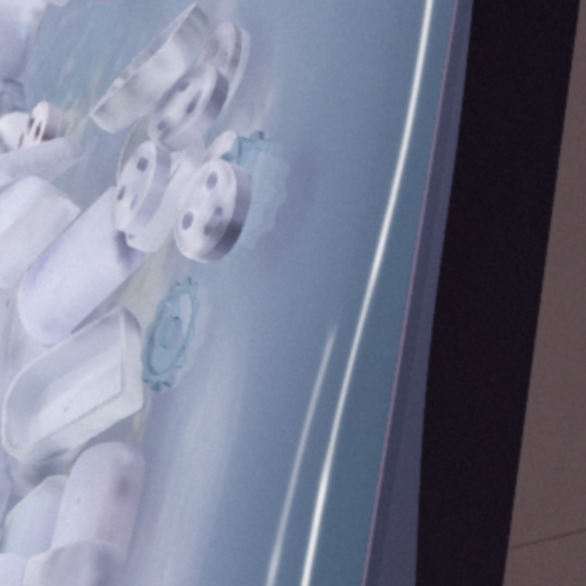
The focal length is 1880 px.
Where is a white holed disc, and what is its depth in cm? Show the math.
Pixel: (177, 108)
Edge pixels: (154, 142), (222, 74)
Apparent size = sqrt((222 - 154)^2 + (142 - 74)^2) = 96 px
True size ≈ 1.7 cm
Distance = focal length * true size / apparent size = 1880 * 1.7 / 96 = 33.3 cm
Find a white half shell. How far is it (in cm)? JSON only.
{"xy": [99, 354], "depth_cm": 35.4}
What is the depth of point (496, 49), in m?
0.295
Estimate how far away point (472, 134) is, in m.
0.288
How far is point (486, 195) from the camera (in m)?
0.287
